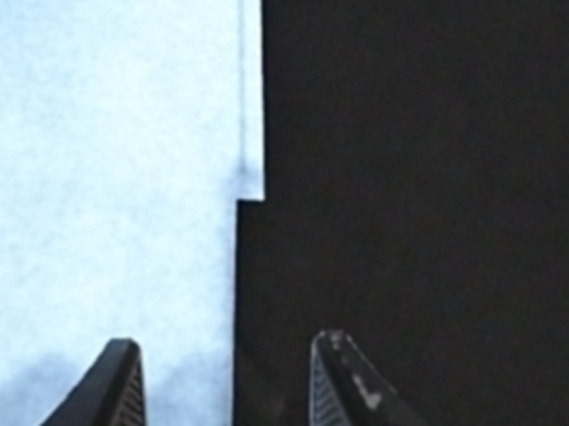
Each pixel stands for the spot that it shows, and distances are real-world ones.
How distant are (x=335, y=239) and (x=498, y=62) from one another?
7.7cm

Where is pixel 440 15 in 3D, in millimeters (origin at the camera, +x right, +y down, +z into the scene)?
(46, -60, 205)

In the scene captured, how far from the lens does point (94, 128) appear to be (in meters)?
0.160

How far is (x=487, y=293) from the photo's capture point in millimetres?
190

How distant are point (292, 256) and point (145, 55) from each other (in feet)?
0.214

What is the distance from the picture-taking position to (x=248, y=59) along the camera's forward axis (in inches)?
6.93

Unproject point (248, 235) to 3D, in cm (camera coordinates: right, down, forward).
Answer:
(-1.0, 0.6, 17.5)

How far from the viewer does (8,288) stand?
0.149 m

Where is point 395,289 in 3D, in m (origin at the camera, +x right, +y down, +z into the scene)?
(0.029, 0.020, 0.183)

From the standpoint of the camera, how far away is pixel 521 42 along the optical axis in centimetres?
21.1

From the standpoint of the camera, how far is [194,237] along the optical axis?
16.3cm

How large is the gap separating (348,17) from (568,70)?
0.071 metres

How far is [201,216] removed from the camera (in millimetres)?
164

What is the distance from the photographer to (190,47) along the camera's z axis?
171 millimetres

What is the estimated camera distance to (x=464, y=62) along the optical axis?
0.669ft
